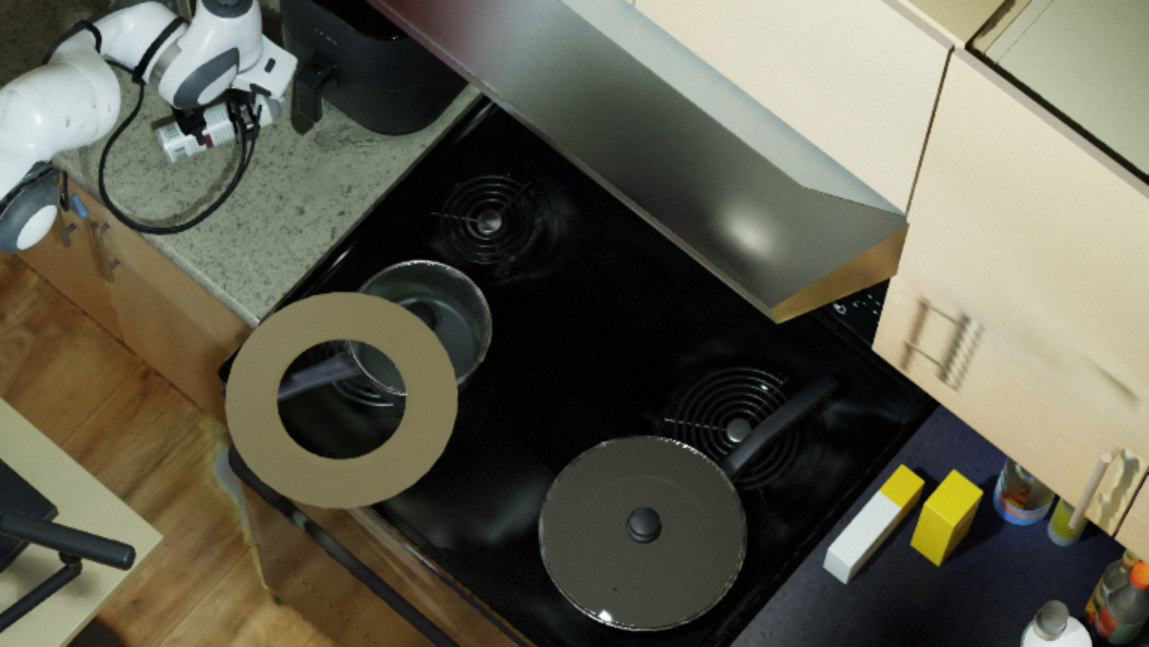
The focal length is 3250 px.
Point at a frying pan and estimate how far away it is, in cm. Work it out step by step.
Position in the image: (789, 411)
Opposite edges: (724, 471), (831, 375)
Size in pixels = √((831 − 724)² + (471 − 375)²) = 144 px
Real size ≈ 19.5 cm
Distance from the camera = focal length × real size ÷ size in pixels = 3250 × 19.5 ÷ 144 = 440.1 cm
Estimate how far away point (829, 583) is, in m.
4.382
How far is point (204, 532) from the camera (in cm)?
535.6
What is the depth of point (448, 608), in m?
4.484
